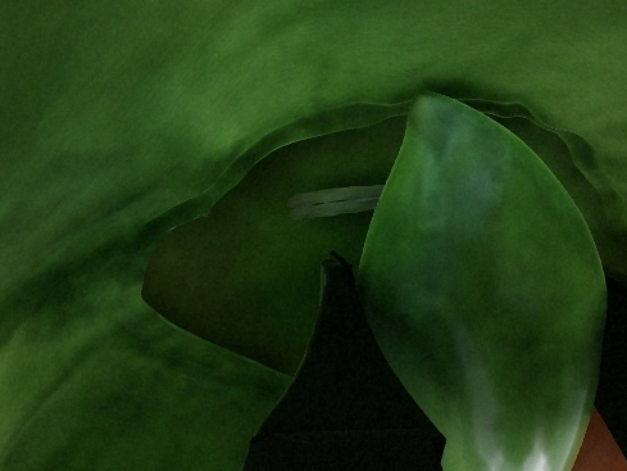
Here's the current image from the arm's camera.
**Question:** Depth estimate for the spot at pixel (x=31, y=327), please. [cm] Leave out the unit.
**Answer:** 7.5

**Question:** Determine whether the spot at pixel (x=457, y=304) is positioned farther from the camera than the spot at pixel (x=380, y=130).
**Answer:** No

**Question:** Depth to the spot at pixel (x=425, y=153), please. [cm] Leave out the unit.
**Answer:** 8.8

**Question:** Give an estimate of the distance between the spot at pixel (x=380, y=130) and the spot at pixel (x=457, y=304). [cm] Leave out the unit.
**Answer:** 6.4

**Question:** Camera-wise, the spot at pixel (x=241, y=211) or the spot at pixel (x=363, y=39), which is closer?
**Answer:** spot at pixel (x=363, y=39)

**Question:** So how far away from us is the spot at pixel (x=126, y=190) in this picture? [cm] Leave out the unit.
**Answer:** 6.7

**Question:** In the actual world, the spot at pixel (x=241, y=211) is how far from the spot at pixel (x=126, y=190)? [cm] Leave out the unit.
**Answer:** 6.4

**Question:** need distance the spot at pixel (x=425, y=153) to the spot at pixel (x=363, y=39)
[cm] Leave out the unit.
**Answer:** 2.6

